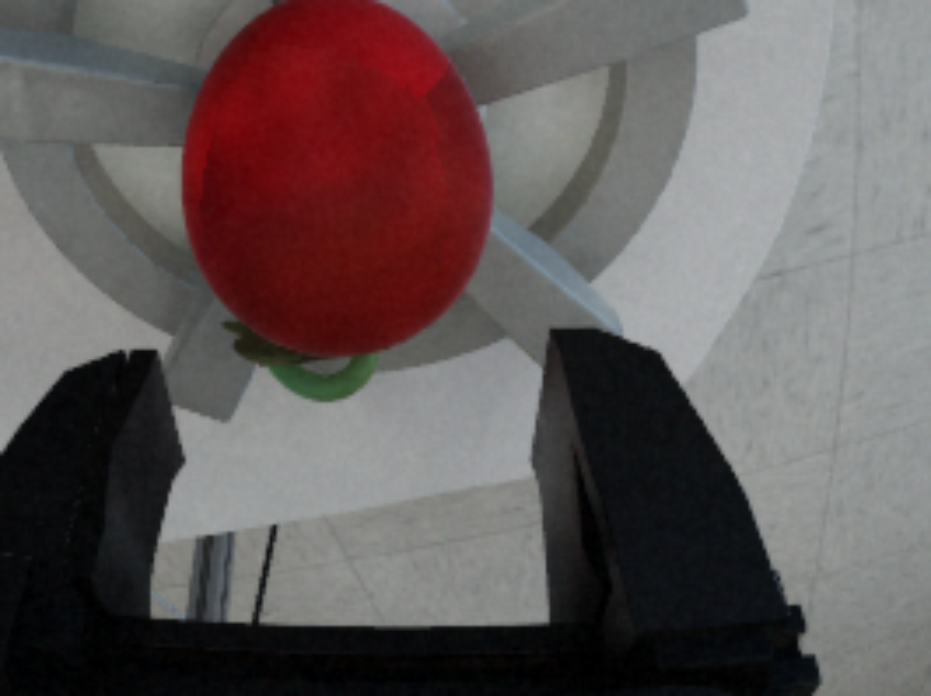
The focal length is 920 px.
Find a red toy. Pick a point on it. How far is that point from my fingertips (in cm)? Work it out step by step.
Where the fingertips would meet: at (351, 423), depth ≈ 12.2 cm
Red toy: at (341, 194), depth ≈ 11.6 cm
Forward = object depth − fingertip depth = 11.6 − 12.2 = -0.6 cm
Right of the fingertips ≈ -0.1 cm
Down from the fingertips ≈ -3.0 cm
Distance = √(forward² + right² + down²) = √((-0.6)² + (-0.1)² + (-3.0)²) = 3.1 cm
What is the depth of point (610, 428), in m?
0.099
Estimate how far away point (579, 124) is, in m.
0.176
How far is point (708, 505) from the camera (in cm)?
9.0
